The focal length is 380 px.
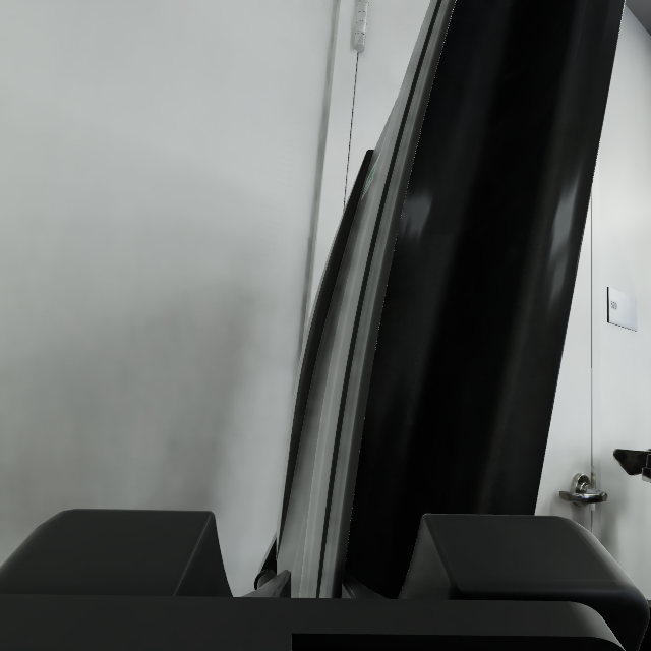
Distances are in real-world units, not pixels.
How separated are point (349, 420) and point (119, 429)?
48.1 centimetres

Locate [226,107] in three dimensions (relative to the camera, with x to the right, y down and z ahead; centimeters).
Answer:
(-16.0, -35.3, 61.6)

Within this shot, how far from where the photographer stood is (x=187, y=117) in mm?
583

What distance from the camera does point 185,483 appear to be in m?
0.545

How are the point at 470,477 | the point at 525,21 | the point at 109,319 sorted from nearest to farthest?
the point at 470,477
the point at 525,21
the point at 109,319

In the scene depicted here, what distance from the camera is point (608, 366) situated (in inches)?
47.72

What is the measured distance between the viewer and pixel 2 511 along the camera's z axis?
0.442 m

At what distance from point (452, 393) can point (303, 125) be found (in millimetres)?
678

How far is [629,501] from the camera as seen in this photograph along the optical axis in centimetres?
121.9

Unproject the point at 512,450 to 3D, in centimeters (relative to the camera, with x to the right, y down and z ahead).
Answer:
(5.3, 3.6, 10.9)

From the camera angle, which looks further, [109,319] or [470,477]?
[109,319]

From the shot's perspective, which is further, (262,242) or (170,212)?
(262,242)

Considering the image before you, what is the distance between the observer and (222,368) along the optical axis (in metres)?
0.583

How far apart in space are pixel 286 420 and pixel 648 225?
1.622 metres

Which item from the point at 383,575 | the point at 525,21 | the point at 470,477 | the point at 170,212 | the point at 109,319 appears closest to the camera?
the point at 470,477

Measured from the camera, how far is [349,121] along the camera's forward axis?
727mm

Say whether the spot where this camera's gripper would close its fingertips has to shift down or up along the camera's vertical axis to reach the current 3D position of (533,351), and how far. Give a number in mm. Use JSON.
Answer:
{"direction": "up", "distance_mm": 85}

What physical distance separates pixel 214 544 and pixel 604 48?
0.180 metres

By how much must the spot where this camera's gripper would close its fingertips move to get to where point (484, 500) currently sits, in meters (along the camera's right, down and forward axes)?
(0.049, -0.043, -0.029)

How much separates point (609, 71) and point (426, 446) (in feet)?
0.465

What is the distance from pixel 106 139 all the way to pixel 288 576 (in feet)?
1.958

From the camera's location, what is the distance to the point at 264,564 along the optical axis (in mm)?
481

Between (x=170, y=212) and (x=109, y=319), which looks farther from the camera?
(x=170, y=212)

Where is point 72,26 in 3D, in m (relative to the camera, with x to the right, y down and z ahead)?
(-0.340, -0.401, 0.512)

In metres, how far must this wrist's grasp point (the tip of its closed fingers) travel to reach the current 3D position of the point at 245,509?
0.502

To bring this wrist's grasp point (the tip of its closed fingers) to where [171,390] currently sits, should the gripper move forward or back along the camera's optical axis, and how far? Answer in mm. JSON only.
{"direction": "forward", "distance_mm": 407}

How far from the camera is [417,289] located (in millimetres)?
157
